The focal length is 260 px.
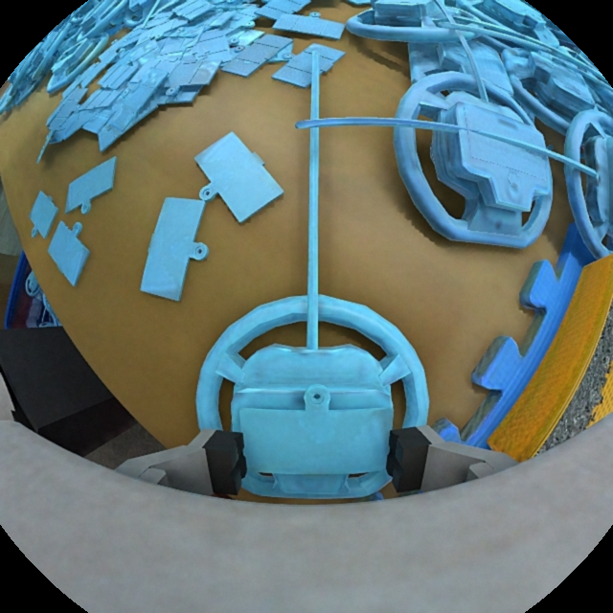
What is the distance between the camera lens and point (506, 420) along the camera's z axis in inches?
3.93

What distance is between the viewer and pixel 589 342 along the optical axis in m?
0.070

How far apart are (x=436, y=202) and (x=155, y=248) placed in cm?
14.0

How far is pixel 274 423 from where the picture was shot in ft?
0.263

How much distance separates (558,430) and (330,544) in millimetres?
158

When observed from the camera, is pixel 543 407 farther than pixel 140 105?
No

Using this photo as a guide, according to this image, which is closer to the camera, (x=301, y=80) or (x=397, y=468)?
(x=397, y=468)

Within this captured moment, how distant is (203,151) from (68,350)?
0.321 meters

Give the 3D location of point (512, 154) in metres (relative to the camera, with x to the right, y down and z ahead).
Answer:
(0.096, -0.070, 0.078)

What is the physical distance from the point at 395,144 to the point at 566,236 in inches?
5.67

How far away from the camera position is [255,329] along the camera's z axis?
105 mm

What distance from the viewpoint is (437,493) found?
3.3cm

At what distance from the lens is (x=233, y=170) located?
11.7 centimetres

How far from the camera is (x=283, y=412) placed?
80mm

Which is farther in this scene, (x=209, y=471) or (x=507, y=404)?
(x=507, y=404)

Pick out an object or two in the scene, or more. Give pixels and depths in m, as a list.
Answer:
- light blue cover plate (323,429): 0.080 m
- light blue rectangular plate (297,74): 0.117 m
- blue foam mat (505,381): 0.103 m
- light blue steering wheel (487,173): 0.083 m

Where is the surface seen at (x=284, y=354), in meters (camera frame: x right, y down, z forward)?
(-0.008, 0.019, 0.100)

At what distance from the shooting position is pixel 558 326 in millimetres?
102
